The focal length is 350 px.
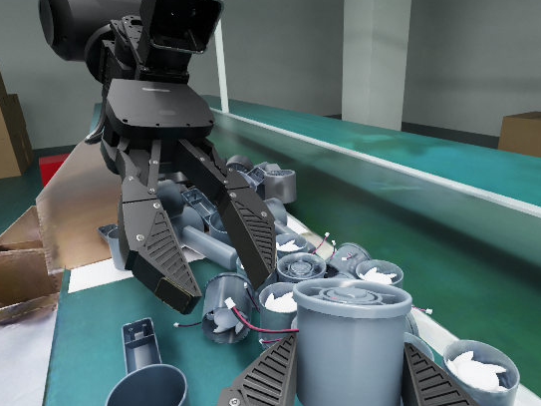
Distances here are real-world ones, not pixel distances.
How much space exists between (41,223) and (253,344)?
0.64 m

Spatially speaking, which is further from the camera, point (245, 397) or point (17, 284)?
point (17, 284)

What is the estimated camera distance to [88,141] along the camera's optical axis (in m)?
0.33

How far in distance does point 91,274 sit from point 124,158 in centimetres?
36.2

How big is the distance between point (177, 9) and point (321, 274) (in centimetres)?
30.2

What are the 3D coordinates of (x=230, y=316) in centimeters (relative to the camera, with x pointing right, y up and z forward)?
(-4.4, -12.4, 38.9)

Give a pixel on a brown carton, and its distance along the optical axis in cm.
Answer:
(7, 322), 84.6 cm

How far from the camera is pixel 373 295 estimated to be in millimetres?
191

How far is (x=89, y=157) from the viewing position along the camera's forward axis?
130.0 cm

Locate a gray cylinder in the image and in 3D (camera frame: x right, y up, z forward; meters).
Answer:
[337, 377], at (0.030, -0.079, 0.161)

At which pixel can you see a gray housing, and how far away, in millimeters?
(145,402), 307 millimeters

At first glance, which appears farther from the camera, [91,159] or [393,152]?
[91,159]

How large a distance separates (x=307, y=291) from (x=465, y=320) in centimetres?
31.6

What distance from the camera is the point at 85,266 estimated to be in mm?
565

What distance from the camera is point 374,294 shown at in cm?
19.0

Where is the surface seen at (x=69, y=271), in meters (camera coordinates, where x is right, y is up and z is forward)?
(-0.313, -0.107, 0.556)

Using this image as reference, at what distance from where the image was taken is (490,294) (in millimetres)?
461

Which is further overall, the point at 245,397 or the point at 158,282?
the point at 158,282

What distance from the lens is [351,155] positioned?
117.6 cm

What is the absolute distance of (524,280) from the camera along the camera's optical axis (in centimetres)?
48.5
